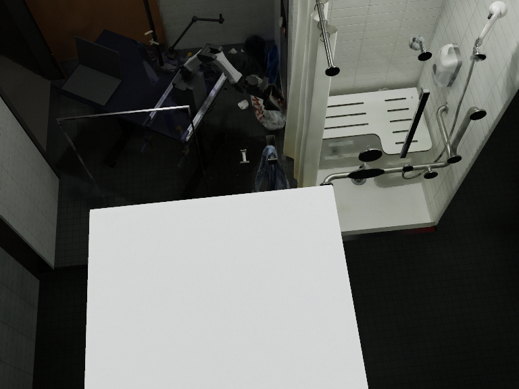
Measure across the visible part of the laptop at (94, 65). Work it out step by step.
Physical span: about 35.5 cm
Opposite edges: (83, 98), (102, 46)
Span in the image = sqrt((102 - 83)^2 + (98 - 46)^2) = 55 px
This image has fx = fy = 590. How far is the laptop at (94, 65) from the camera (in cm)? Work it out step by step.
Distance from the camera = focal length * physical span / span in the image = 590 * 35.5 / 55 = 380.8 cm
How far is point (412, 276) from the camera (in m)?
4.208
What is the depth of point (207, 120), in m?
4.846
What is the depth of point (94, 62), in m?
3.859
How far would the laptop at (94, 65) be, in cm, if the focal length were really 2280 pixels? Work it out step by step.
Distance from the camera = focal length * physical span / span in the image = 2280 * 35.5 / 55 = 1471.6 cm
